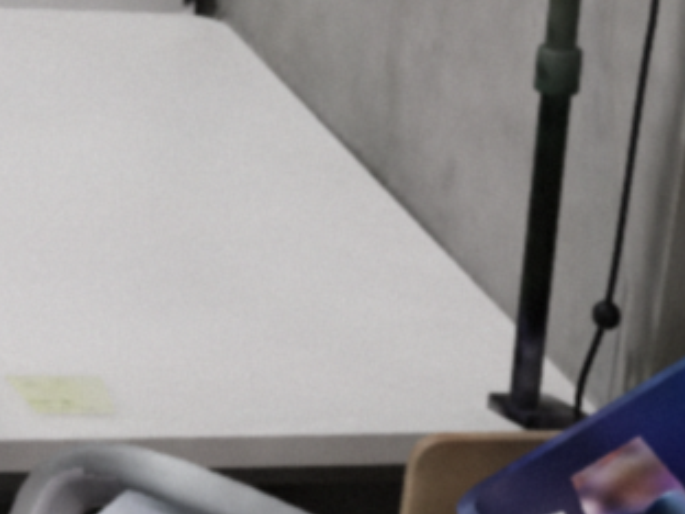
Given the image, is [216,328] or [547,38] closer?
[547,38]

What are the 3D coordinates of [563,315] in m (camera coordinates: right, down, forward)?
(0.187, 0.049, 2.865)

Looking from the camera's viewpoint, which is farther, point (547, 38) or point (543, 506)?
point (547, 38)

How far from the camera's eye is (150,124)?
3394mm

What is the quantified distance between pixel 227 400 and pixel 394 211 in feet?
1.806

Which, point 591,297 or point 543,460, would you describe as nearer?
point 543,460

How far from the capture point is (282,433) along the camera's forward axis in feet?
8.726

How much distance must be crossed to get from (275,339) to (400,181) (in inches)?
17.01

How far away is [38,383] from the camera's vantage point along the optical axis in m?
2.693

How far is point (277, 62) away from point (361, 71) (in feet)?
0.892

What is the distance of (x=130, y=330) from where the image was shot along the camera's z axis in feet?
9.304

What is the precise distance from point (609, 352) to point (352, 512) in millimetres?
664

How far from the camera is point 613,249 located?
108.85 inches

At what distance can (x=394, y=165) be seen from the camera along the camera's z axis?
3267 millimetres

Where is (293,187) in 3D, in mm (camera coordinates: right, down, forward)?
(-48, -67, 3253)

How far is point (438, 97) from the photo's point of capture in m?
3.153

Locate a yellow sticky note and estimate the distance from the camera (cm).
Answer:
[95,394], 268.5 cm

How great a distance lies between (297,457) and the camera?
2669 millimetres
